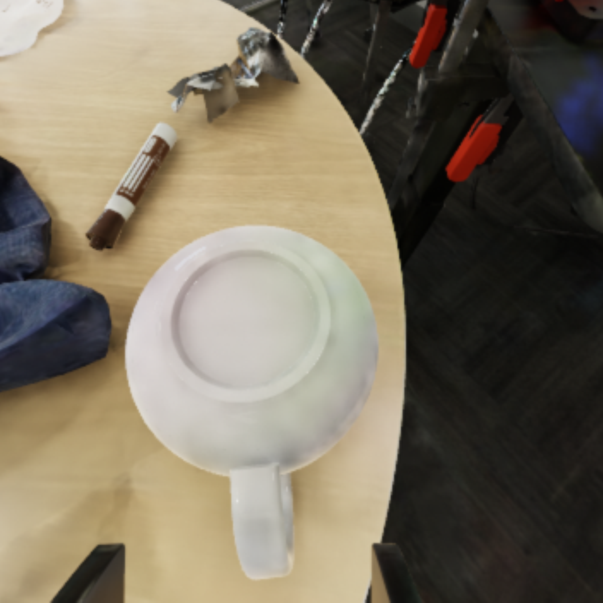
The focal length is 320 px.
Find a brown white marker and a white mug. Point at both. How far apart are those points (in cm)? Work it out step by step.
Brown white marker: at (158, 137), depth ≈ 25.8 cm
White mug: at (288, 341), depth ≈ 11.9 cm
Gap in the image plane ≈ 18.1 cm
Depth gap = 25.8 − 11.9 = 13.9 cm
Distance = √(gap in the image plane² + depth gap²) = √(18.1² + 13.9²) = 22.8 cm
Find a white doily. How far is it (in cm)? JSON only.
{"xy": [29, 16], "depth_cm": 35.0}
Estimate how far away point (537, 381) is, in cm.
90.8
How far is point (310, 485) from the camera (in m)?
0.175
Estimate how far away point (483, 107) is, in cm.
37.9
